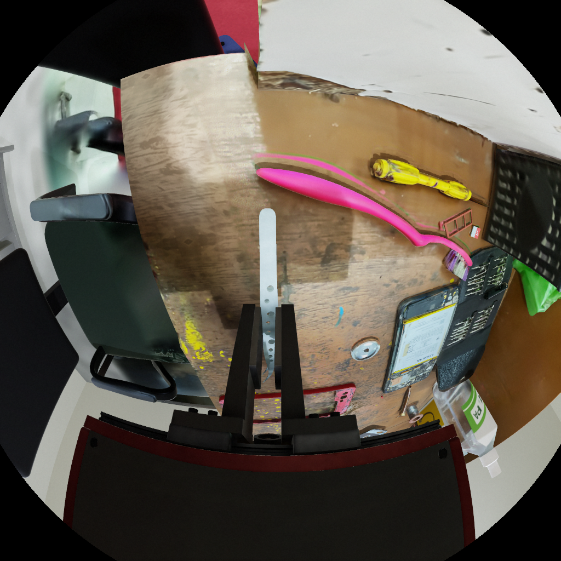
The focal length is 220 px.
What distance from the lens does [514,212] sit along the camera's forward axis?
0.328ft

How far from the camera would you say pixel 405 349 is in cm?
19.6

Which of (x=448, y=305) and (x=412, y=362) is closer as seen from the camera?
(x=448, y=305)

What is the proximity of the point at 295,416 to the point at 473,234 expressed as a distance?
194mm

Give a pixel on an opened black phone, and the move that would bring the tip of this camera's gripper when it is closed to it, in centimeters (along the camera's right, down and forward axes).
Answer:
(424, 314), offset (13.8, 0.7, 4.7)

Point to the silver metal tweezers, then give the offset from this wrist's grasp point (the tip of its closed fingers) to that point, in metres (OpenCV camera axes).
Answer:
(269, 223), offset (0.001, -0.050, -0.026)

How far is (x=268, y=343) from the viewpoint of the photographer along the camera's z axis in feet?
0.438

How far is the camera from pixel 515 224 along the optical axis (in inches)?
4.01

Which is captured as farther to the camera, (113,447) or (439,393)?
(439,393)

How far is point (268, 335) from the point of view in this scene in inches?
5.13

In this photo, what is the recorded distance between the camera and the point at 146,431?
63 millimetres

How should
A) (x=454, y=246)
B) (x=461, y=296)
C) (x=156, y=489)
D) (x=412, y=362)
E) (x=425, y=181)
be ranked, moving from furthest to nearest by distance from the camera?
1. (x=412, y=362)
2. (x=461, y=296)
3. (x=454, y=246)
4. (x=425, y=181)
5. (x=156, y=489)

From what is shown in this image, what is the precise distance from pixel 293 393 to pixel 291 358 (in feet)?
0.054

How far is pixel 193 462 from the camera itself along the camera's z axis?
0.051 m

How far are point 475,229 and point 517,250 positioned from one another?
43 millimetres

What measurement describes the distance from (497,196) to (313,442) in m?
0.217

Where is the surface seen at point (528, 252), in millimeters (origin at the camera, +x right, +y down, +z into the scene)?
(188, -21, 93)

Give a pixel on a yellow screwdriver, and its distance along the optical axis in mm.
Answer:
[395, 168], 104 mm

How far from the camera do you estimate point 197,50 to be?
0.636 feet

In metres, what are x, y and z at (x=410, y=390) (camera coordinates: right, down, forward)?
(0.185, 0.157, 0.256)

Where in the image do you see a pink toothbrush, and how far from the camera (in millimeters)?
[282, 179], 104 millimeters
